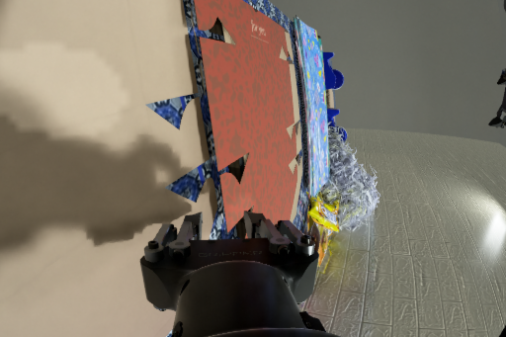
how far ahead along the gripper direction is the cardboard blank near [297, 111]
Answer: roughly 12.4in
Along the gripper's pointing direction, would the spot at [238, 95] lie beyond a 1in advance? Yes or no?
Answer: yes
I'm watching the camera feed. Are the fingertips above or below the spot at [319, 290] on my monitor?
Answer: above
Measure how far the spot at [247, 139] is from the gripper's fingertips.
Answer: roughly 4.1in
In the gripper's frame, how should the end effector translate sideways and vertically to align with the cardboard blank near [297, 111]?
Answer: 7.3in to the right; 5.5in up
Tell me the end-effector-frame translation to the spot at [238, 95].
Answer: 0.8in to the right; 4.8in up; 2.1in forward
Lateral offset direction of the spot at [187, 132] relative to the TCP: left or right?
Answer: left
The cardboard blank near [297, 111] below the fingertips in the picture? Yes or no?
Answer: no
